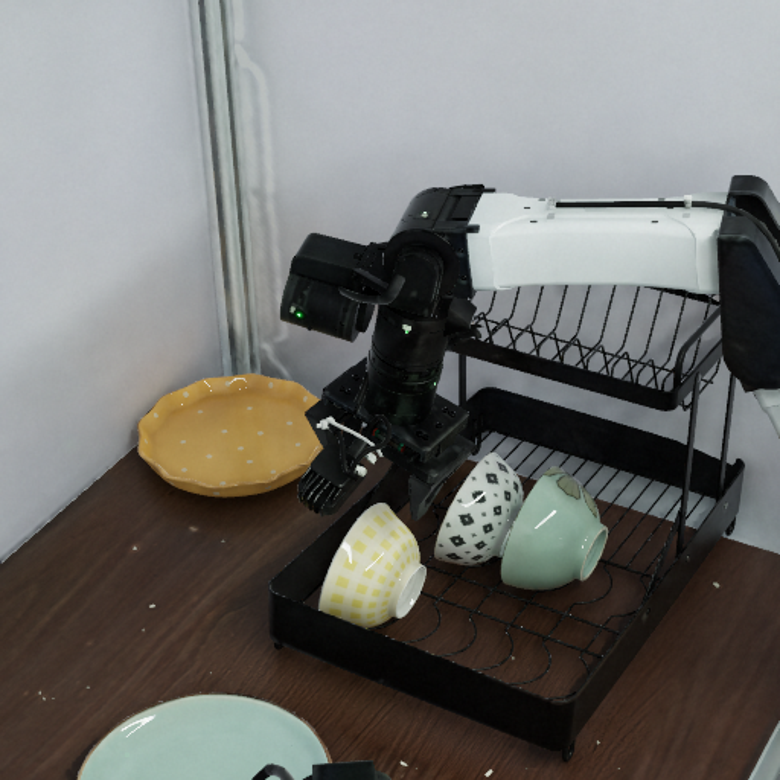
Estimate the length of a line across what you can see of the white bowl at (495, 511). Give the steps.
Actual size ≈ 10.1 cm
Edge pixels: (462, 565), (502, 460)
Size in the image = √((502 − 462)² + (565 − 460)²) = 112 px
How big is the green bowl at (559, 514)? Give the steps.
Actual size ≈ 10.0 cm
Edge pixels: (532, 589), (583, 486)
Size in the image = √((583 − 532)² + (589 − 486)²) = 115 px
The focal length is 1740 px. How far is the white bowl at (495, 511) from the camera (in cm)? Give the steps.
Depth = focal length × actual size ÷ size in the image = 1740 × 10.1 ÷ 112 = 156.9 cm
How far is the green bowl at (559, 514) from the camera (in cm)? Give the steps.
Depth = focal length × actual size ÷ size in the image = 1740 × 10.0 ÷ 115 = 151.3 cm
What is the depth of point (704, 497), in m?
1.684
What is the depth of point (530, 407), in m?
1.740
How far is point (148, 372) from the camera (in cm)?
176.5
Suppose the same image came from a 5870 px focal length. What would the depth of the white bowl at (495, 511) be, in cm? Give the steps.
Depth = focal length × actual size ÷ size in the image = 5870 × 10.1 ÷ 112 = 529.3 cm
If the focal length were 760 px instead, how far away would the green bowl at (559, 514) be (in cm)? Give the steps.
Depth = focal length × actual size ÷ size in the image = 760 × 10.0 ÷ 115 = 66.1 cm
